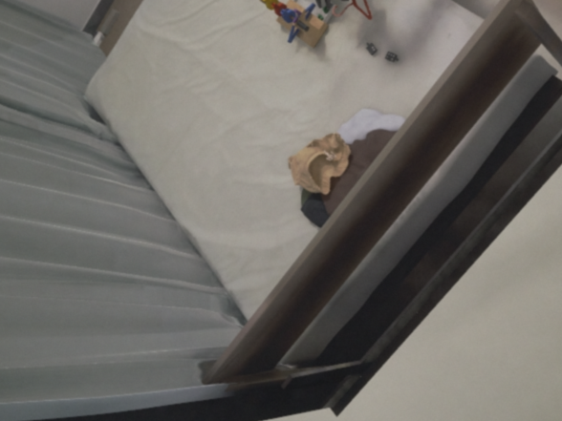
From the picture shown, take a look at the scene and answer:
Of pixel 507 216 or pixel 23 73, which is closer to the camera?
pixel 507 216

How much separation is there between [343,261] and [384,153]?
0.477 m

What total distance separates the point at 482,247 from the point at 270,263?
84.3 centimetres

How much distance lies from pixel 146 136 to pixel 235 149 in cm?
60.9

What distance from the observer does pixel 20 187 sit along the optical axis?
7.693ft

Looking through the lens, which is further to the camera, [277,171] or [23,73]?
[23,73]

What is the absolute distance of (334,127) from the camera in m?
2.537

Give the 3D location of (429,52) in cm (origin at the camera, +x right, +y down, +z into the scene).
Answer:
(54.4, -57.7, 234.0)

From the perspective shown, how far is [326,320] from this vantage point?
2.491 meters

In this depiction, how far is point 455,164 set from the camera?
2.247 m

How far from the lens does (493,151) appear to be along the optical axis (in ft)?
7.667

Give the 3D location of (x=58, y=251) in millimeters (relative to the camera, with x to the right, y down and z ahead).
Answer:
(-775, 143, 2252)

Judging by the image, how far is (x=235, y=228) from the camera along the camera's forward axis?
2764 mm

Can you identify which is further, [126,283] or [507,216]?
[507,216]

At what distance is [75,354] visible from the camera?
1.839 m

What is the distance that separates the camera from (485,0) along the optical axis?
2675mm

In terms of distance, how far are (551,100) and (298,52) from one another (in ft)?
3.352
